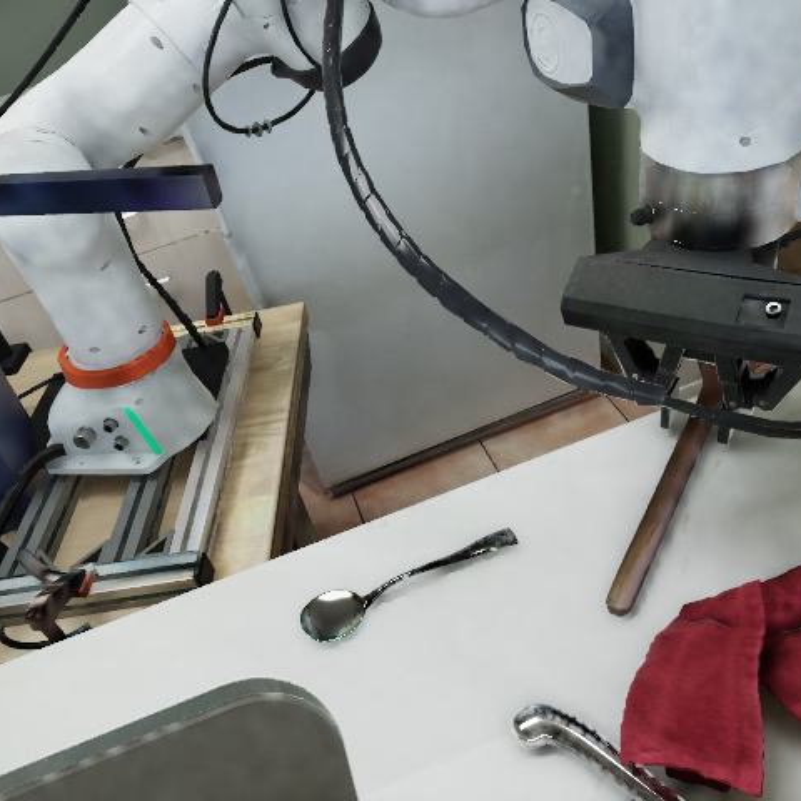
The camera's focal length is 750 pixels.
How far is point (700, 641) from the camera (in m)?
0.396
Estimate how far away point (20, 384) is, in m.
1.197
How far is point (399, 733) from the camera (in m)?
0.437
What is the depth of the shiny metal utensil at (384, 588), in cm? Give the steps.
Actual size ≈ 15.8 cm
Edge pixels: (303, 629), (508, 527)
Size in the image = √((508 - 303)² + (629 - 527)²) = 229 px
Depth = focal length × actual size / size in the image = 750 × 15.8 / 229 = 51.7 cm
